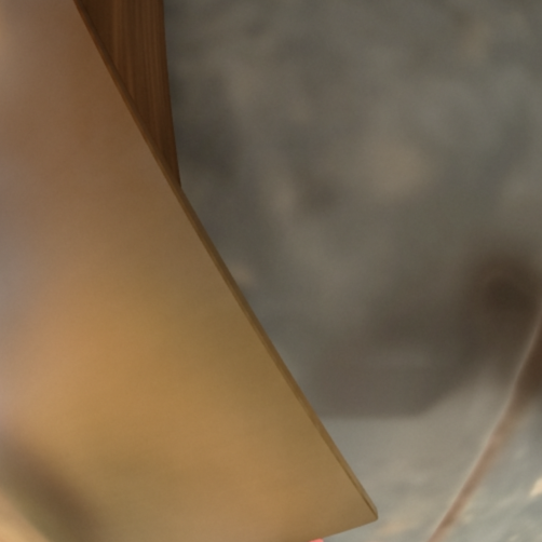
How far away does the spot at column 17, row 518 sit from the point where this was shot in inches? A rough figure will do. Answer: 3
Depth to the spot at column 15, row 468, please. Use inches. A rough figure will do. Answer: 3
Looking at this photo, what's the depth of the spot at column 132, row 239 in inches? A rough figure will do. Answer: 2
